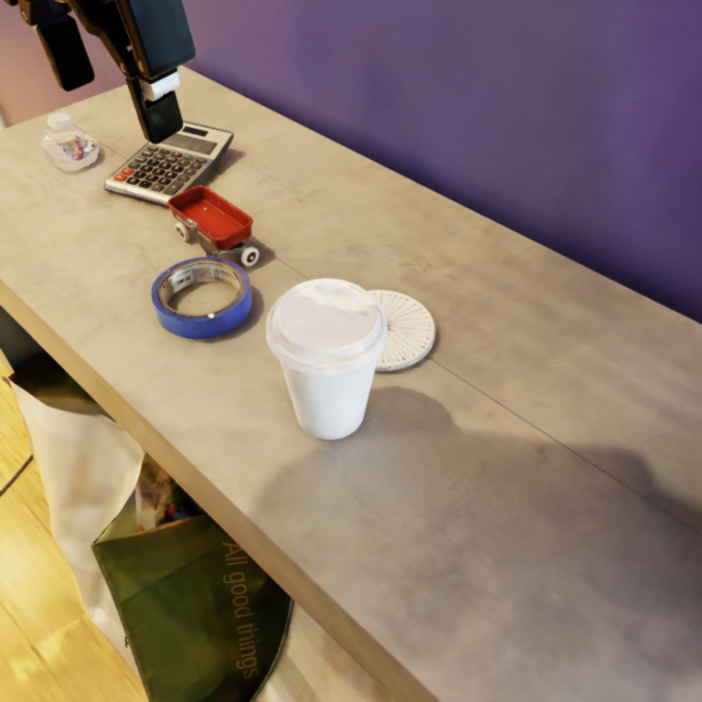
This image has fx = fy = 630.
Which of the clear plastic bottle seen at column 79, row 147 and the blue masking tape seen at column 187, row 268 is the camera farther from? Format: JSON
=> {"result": "clear plastic bottle"}
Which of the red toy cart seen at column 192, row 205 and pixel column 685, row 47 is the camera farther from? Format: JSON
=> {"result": "red toy cart seen at column 192, row 205"}
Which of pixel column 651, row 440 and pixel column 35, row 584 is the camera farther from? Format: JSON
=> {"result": "pixel column 35, row 584"}
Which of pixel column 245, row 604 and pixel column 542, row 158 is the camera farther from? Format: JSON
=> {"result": "pixel column 245, row 604"}
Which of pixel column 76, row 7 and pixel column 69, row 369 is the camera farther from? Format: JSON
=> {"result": "pixel column 69, row 369"}
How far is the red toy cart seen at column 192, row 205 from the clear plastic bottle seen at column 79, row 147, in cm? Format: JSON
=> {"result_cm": 19.5}
